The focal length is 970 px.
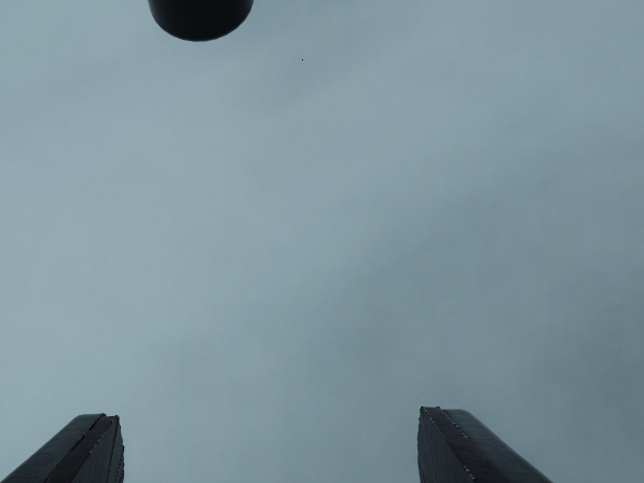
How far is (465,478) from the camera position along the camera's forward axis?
113 millimetres

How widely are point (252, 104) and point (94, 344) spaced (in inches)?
3.33

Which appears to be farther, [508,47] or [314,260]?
[508,47]

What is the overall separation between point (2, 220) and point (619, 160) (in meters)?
0.17

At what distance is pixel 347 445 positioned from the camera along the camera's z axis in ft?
0.78

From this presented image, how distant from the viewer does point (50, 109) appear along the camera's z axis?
0.29 m

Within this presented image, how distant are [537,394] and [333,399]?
0.05 metres

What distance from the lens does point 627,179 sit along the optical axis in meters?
0.26

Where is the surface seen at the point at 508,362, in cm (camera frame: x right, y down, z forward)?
(4.6, 3.0, 24.2)

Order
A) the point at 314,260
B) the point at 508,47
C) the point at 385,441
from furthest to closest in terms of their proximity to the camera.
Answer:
the point at 508,47, the point at 314,260, the point at 385,441

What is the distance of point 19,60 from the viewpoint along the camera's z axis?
0.30 meters

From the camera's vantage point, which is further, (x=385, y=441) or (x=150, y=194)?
(x=150, y=194)

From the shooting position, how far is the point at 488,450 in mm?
121

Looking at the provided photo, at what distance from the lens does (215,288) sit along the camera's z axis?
10.22 inches

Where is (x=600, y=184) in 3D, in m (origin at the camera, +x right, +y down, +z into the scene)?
(0.075, -0.015, 0.262)

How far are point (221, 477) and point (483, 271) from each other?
0.279 feet

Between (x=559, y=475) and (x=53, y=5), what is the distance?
21.1 cm

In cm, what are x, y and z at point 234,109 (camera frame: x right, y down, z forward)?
(-2.6, -3.9, 28.6)

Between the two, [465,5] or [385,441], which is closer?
[385,441]

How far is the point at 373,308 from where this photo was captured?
25.2cm

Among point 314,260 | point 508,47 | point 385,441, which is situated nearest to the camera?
point 385,441

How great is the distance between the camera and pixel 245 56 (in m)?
0.29

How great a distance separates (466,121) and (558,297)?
2.31 inches
